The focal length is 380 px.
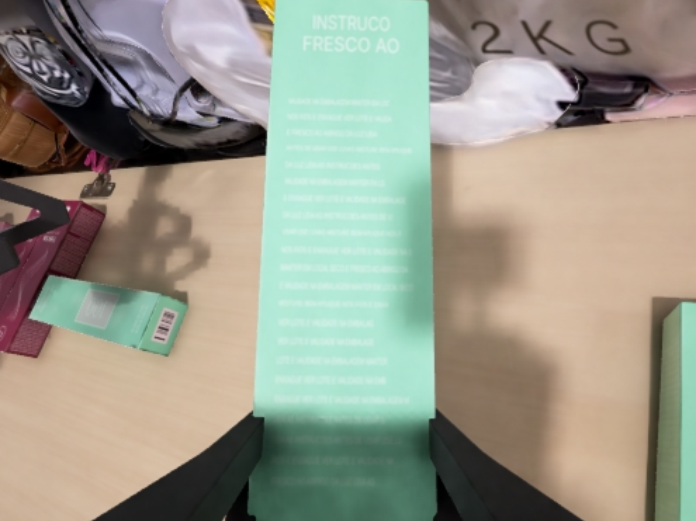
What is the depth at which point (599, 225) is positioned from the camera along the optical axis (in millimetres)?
223

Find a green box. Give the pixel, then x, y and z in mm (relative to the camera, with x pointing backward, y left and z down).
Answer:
(127,319), at (-319, 183, 52)

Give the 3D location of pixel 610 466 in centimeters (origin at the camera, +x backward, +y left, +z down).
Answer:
(-17.1, -12.8, 10.1)

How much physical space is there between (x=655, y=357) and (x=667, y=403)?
2.7 centimetres

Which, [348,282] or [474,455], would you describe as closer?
[474,455]

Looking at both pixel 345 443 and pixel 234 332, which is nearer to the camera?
pixel 345 443

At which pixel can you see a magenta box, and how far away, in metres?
(51, 246), 0.420 metres

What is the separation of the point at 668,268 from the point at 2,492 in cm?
55.3

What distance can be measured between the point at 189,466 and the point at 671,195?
0.267m

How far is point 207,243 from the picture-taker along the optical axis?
36.3 cm

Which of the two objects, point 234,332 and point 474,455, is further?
point 234,332

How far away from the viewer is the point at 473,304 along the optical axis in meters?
0.234

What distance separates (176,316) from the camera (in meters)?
0.328

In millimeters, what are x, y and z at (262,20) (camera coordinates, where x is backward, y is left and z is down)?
(-261, 54, -150)

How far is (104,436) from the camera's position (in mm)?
317

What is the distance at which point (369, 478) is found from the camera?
0.293 feet

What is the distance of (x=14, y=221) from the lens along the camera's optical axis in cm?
55.3

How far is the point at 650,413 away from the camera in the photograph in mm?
174

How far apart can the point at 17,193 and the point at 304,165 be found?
0.233m
